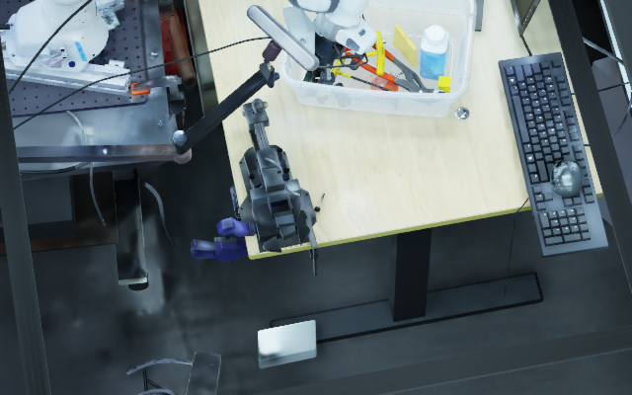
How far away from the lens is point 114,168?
14.623 feet

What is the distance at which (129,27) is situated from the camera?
459.4cm

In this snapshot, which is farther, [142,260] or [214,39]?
[142,260]

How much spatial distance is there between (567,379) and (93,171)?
129.3cm

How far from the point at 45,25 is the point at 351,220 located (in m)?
0.776

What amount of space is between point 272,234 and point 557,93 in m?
0.679

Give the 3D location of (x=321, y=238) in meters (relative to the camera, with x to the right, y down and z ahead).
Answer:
(0.011, 0.085, 4.307)

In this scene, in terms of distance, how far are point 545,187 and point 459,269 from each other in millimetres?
854

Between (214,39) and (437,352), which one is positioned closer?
(214,39)

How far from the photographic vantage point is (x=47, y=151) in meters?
4.010

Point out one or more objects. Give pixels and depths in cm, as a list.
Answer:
- pliers [409, 73]: 446.4 cm
- blue bottle [432, 53]: 437.2 cm
- black keyboard [573, 219]: 423.8 cm
- large yellow hex key [380, 58]: 445.9 cm
- clear container [358, 74]: 447.7 cm

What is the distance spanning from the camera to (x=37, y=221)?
16.299 ft

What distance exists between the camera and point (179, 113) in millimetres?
4617

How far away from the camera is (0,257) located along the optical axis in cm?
513.6

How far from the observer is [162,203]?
5022 mm

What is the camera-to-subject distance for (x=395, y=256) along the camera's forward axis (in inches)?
184.61

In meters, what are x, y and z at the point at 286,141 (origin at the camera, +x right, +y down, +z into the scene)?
(-0.062, -0.119, 4.413)

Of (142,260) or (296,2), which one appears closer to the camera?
(296,2)
